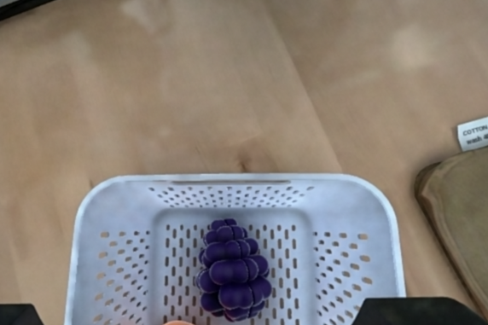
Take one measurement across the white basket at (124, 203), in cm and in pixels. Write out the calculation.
Real size ≈ 15.4 cm
Edge pixels: (69, 279), (404, 279)
Apparent size = 404 - 69 = 335 px
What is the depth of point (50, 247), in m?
0.21
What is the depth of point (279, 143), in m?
0.20
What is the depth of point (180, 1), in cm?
23.1
